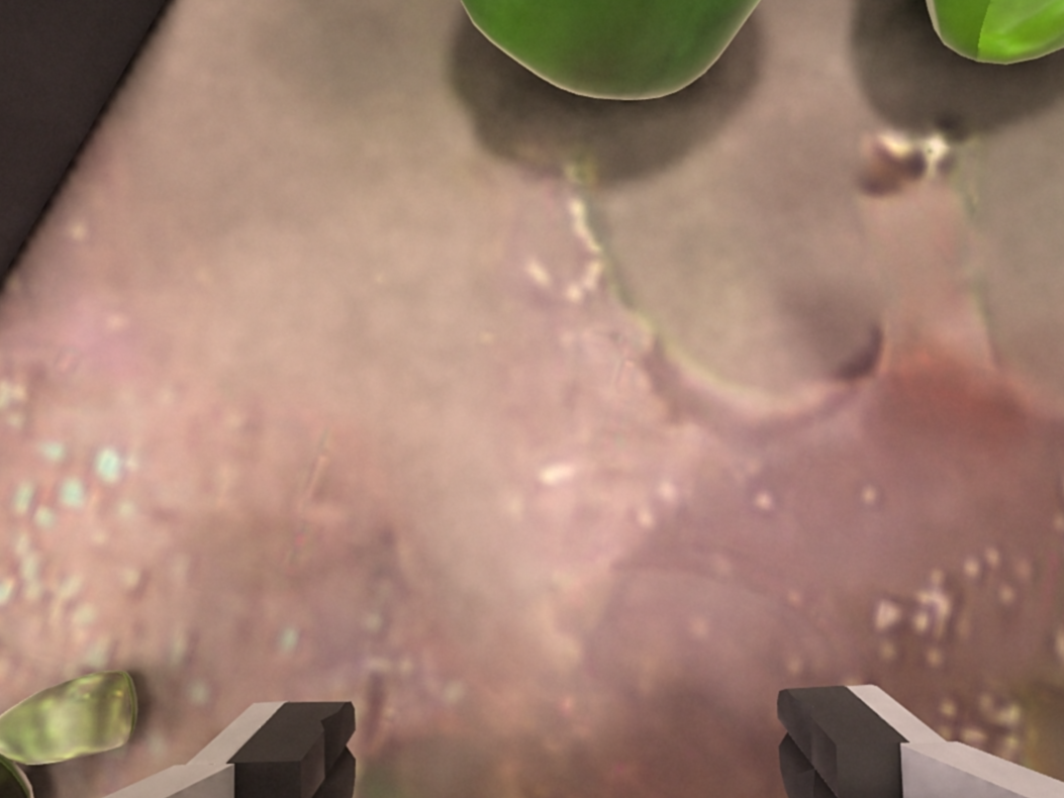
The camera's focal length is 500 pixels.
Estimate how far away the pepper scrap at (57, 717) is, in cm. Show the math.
Actual size ≈ 2.1 cm
Endpoints: (49, 687), (70, 759)
Apparent size = √((70 − 49)² + (759 − 687)²) = 75 px
Distance = focal length × actual size ÷ apparent size = 500 × 2.1 ÷ 75 = 14.0 cm
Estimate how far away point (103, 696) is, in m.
0.140
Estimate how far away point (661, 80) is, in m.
0.144
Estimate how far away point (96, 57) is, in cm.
15.8
